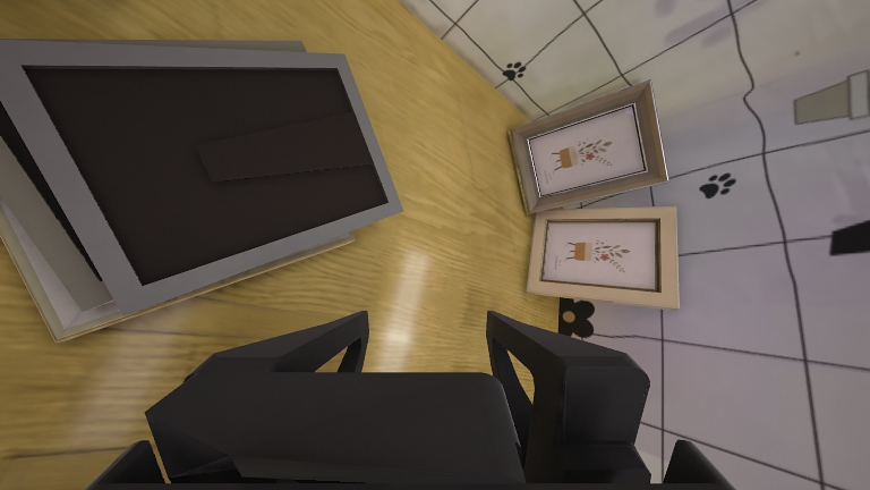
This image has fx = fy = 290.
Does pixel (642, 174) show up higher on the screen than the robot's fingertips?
Yes
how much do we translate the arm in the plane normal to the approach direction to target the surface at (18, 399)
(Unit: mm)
Left by 234 millimetres, down by 54 millimetres
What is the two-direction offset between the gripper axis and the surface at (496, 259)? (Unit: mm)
Right by 97 millimetres, down by 68 millimetres
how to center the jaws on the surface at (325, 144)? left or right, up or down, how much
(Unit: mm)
Left by 84 millimetres, up by 88 millimetres
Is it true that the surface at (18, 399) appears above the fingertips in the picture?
No
